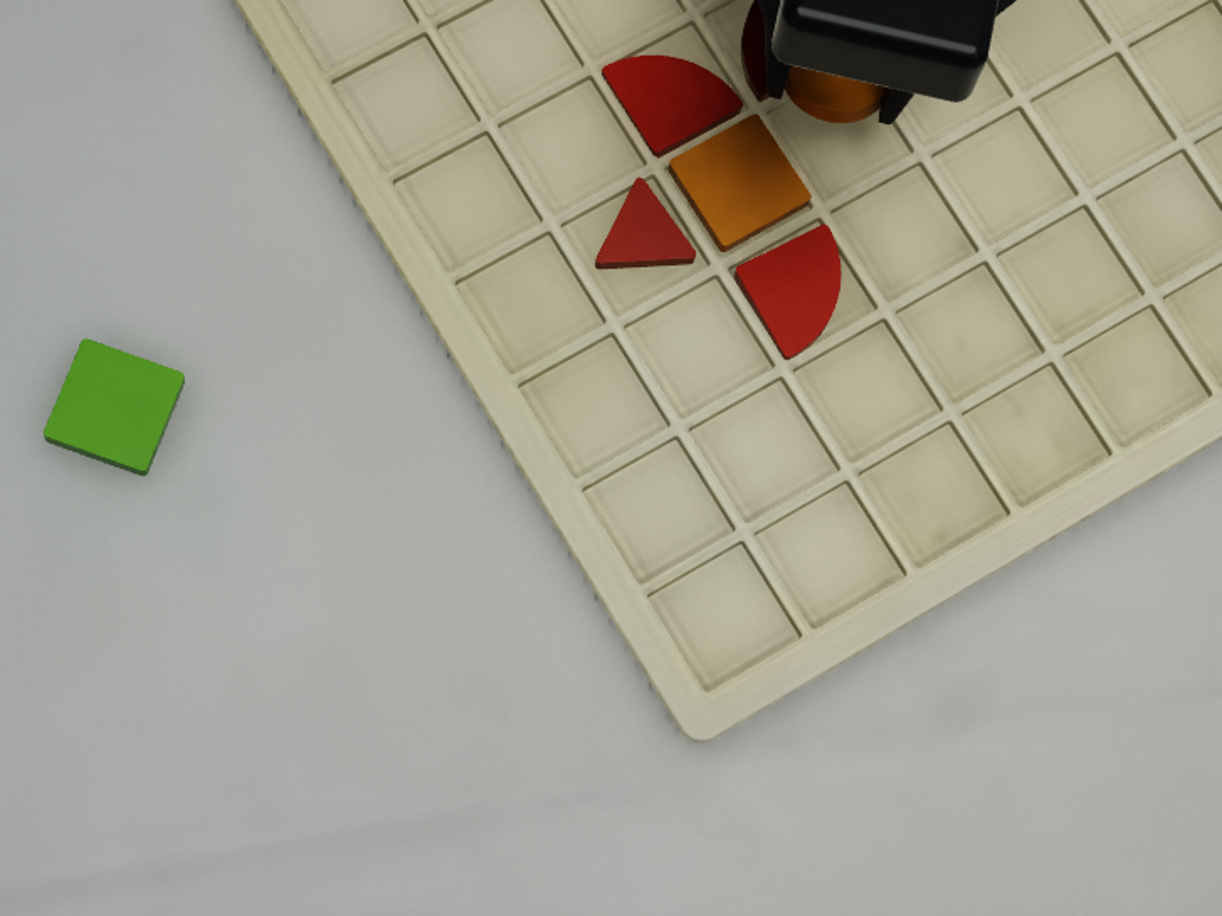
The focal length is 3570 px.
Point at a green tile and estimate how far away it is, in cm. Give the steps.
Location: (125, 429)
Endpoints: (62, 386), (166, 427)
Apparent size = √((166 − 62)² + (427 − 386)²) = 112 px
True size ≈ 2.6 cm
Distance = focal length × true size ÷ apparent size = 3570 × 2.6 ÷ 112 = 82.9 cm
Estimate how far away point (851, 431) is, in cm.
84.7
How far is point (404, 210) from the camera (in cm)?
85.1
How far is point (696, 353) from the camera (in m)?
0.850
